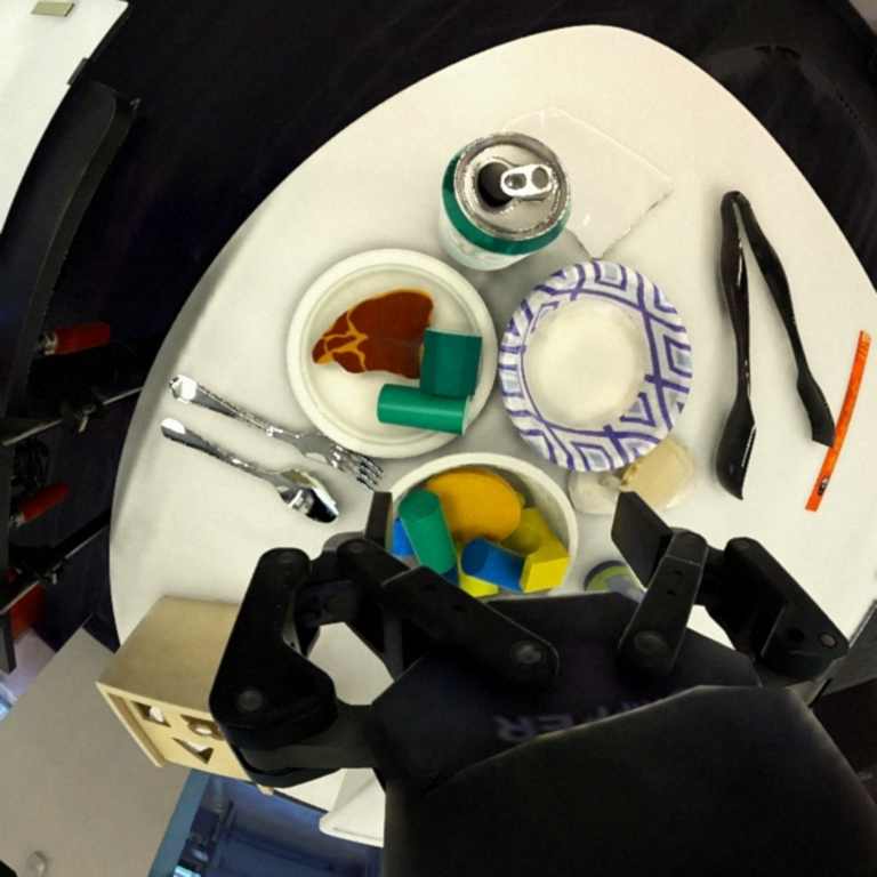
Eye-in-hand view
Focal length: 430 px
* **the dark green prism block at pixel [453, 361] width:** 3.7 cm.
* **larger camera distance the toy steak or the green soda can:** The toy steak.
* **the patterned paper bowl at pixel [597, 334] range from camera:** 30.5 cm.
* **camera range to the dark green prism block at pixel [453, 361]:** 27.1 cm.
